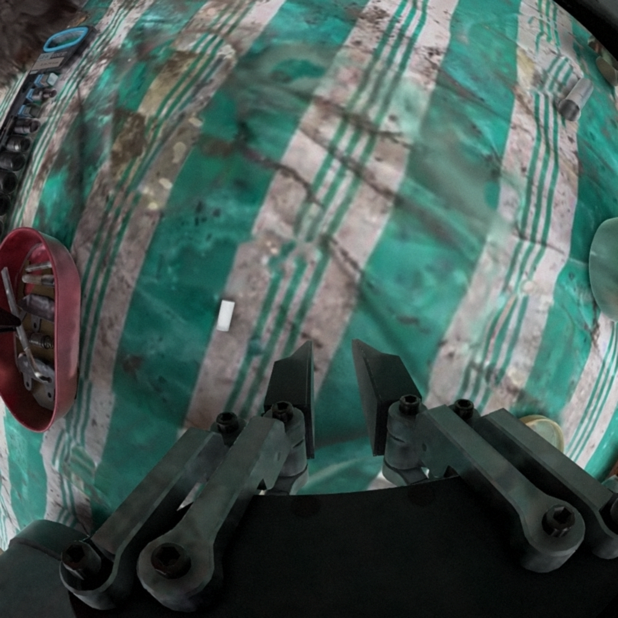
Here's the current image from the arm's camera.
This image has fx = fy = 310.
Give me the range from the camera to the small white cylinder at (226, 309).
22 cm
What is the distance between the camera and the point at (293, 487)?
7 cm
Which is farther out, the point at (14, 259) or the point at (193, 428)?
The point at (14, 259)
